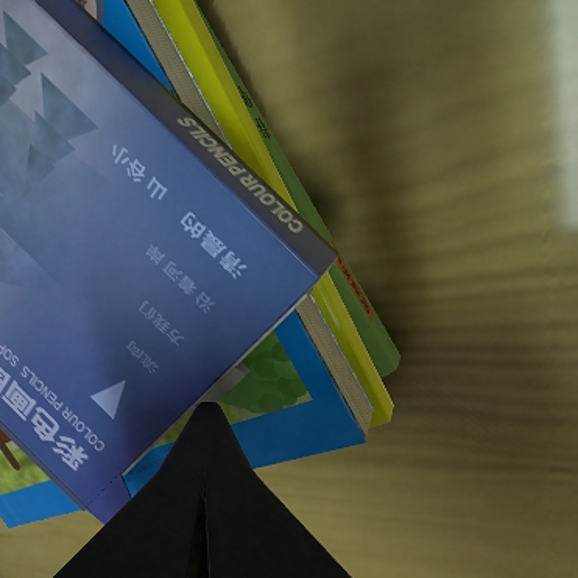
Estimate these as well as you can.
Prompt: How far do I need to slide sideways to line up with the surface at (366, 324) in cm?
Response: Right: 4.5 cm

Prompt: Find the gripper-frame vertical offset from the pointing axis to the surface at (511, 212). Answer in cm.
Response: Up: 3.8 cm

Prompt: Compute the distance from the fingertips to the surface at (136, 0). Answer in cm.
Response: 9.3 cm

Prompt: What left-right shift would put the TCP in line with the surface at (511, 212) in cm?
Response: Right: 7.8 cm

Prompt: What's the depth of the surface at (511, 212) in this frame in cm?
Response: 12.7 cm

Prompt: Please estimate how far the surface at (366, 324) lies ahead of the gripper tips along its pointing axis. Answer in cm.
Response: 3.4 cm

